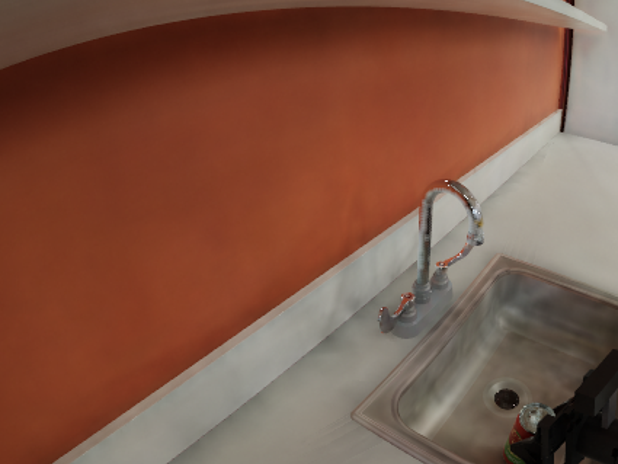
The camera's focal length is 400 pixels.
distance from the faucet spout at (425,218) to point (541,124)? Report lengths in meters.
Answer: approximately 1.022 m
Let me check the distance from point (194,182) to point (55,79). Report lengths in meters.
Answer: approximately 0.177 m
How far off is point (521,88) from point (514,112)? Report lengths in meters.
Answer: approximately 0.091 m
